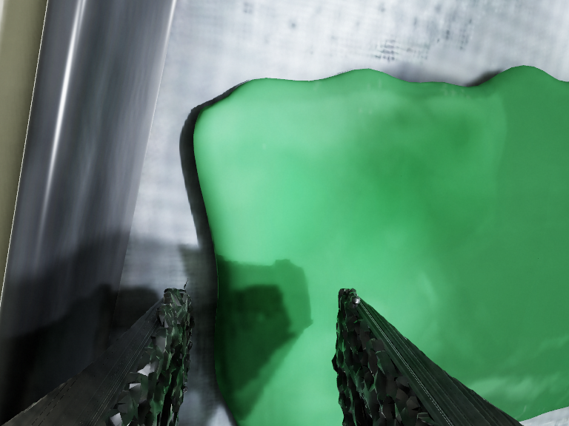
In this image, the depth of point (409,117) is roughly 111 mm.
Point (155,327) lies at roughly 75 mm from the camera.
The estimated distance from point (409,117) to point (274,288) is 55 mm.
